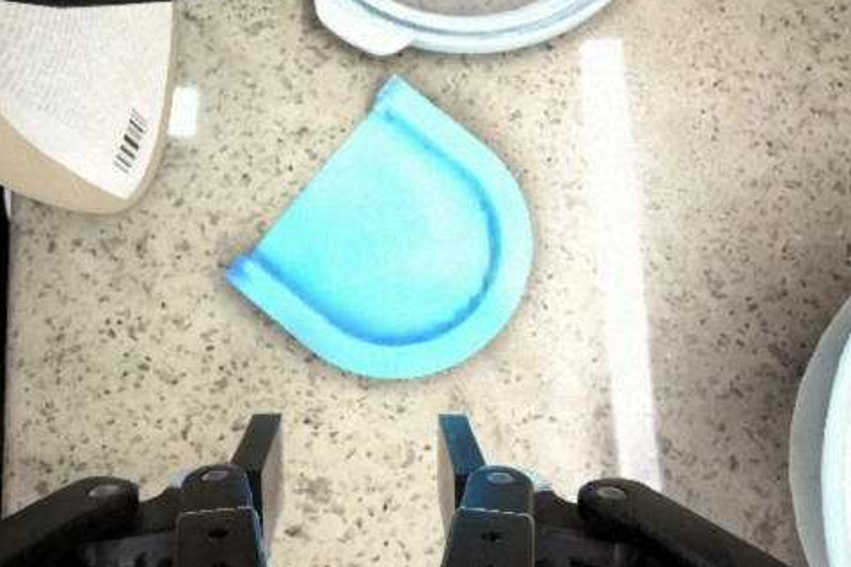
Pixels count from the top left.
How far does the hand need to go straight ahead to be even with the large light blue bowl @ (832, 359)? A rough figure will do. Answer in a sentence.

Along where the gripper points, the separation between its tips and the large light blue bowl @ (832, 359) is 0.04 m.

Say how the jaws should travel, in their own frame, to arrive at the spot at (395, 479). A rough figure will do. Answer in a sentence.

I can touch the spot at (395, 479) with my fingertips by moving 0.01 m to the right, 0.06 m down and 0.11 m forward.

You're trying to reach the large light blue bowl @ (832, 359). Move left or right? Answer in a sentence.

The lateral correction needed for the large light blue bowl @ (832, 359) is to the right.

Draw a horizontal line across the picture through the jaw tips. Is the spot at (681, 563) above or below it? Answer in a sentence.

The spot at (681, 563) appears below the jaw tips in the picture.

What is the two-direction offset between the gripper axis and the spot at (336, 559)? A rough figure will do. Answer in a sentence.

Lining up the fingers on the spot at (336, 559) means moving them 0.01 m to the left and 0.09 m down.

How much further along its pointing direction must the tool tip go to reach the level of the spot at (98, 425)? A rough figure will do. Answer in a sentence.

Counting only the direction the gripper points, the spot at (98, 425) is ahead of the jaw tips by 0.12 m.

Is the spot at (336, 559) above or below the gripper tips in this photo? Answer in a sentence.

The spot at (336, 559) appears below the gripper tips in the photo.

